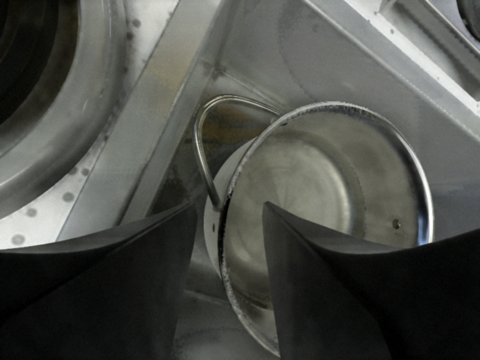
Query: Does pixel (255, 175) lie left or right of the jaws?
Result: Going by the photo, right.
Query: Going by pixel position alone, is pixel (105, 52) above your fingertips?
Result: Yes.
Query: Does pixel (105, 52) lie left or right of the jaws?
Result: Going by the photo, left.
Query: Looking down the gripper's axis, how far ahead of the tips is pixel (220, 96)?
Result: 2.7 cm forward.
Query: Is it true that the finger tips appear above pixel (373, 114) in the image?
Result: No.
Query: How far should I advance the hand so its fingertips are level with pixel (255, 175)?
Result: Roughly 5.3 cm.
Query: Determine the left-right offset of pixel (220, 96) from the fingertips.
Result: I'd say 0.3 cm left.
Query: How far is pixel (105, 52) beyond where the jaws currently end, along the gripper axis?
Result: Looks like 0.7 cm.
